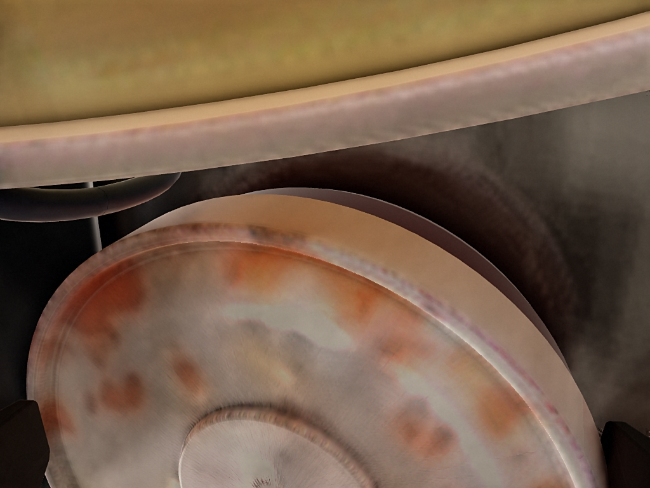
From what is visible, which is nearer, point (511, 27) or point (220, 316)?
point (511, 27)

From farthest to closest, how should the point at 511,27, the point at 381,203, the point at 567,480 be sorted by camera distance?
the point at 381,203 > the point at 567,480 > the point at 511,27

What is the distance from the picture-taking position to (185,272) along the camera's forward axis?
10.6 cm

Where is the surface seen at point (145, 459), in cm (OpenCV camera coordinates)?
(-3.9, 4.7, 13.1)

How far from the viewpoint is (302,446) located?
10.9cm

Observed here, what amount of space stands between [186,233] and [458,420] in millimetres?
54

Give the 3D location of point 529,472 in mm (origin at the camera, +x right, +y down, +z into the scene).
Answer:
(33, 37, 96)

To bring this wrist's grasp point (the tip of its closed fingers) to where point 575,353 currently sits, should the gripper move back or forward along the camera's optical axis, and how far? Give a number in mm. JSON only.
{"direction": "forward", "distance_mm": 28}

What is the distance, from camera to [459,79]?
4.7 cm

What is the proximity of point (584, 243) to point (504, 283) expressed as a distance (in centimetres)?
3.0

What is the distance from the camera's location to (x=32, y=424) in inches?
4.11

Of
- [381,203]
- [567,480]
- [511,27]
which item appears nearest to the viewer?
[511,27]

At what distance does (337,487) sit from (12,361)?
0.074m

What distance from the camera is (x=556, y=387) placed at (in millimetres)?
92

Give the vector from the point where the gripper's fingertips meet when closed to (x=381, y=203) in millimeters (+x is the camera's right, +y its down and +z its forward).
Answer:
(12, -43, 7)

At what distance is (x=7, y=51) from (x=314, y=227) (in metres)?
0.048

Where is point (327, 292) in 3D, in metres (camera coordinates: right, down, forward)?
(0.000, 0.008, 0.097)

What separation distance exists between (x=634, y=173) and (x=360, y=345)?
2.71 inches

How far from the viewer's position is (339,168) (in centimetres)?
13.8

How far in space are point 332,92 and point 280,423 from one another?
0.073 m

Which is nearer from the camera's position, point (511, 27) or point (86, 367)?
point (511, 27)

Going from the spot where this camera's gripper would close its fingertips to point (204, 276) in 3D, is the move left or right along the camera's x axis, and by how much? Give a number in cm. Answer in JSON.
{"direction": "left", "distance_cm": 2.0}

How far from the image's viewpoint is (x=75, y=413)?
133 mm

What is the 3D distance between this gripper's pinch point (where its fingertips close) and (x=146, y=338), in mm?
38

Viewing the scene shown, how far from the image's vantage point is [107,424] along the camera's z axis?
131 mm

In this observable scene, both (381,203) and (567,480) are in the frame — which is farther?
(381,203)

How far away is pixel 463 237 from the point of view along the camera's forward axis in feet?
0.443
